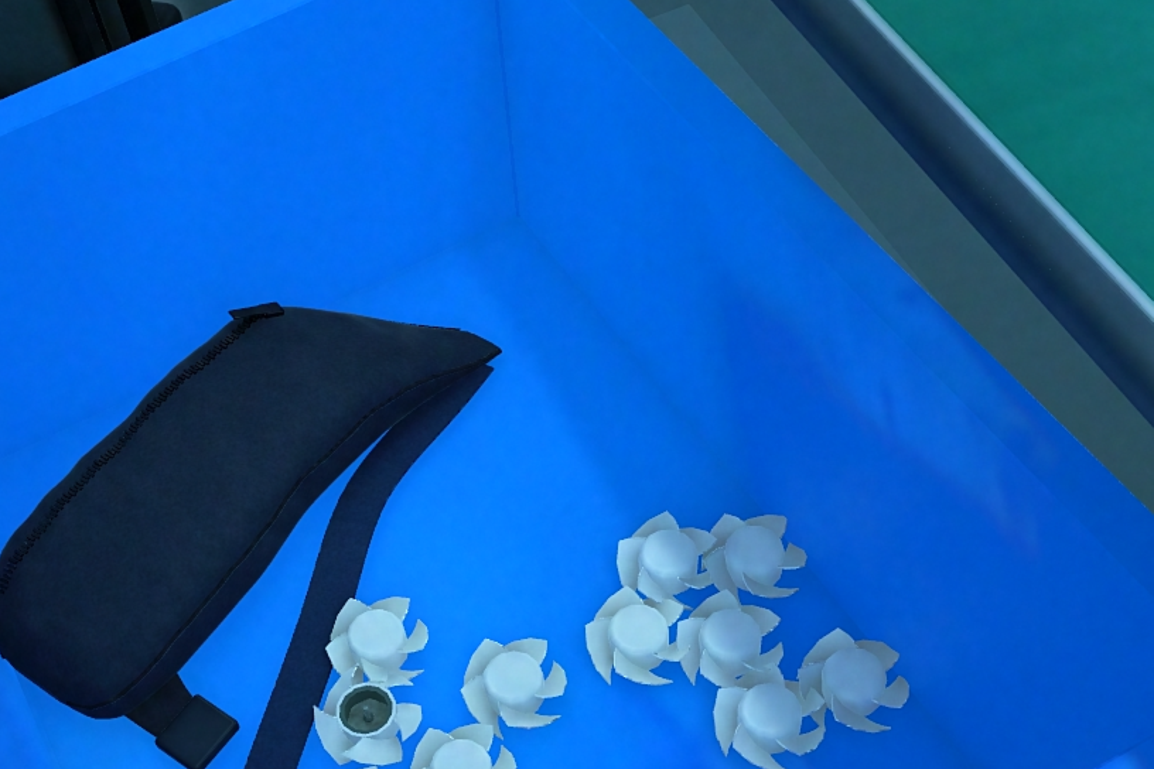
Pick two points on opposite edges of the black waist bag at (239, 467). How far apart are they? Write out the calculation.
Actual size ≈ 22.4 cm
Endpoints: (72, 708), (348, 312)
Size in pixels = √((348 - 72)² + (708 - 312)²) = 483 px
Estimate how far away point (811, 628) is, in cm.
64.4
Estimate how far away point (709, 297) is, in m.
0.627
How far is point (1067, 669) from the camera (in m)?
0.502
